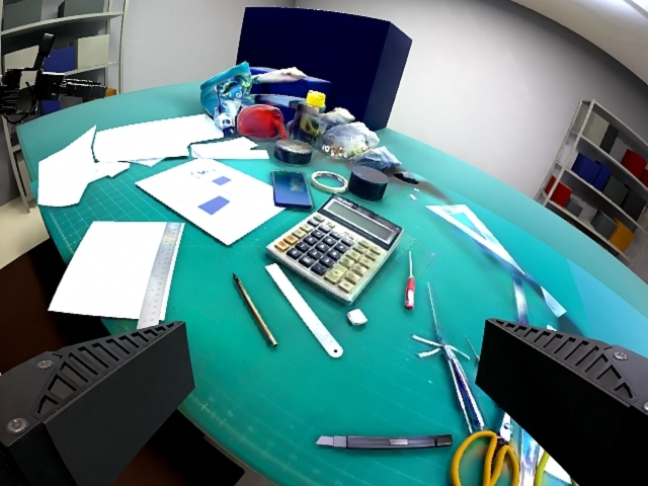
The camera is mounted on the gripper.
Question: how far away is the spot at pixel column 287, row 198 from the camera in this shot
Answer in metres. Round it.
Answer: 0.56

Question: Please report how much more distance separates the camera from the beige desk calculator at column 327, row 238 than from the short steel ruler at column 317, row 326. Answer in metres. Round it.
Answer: 0.11

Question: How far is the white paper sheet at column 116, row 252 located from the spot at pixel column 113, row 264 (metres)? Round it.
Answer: 0.03

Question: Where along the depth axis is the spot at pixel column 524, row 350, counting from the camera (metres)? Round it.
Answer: 0.06

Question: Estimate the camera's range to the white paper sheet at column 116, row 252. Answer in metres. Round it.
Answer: 0.35

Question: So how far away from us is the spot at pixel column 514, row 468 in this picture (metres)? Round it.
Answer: 0.21

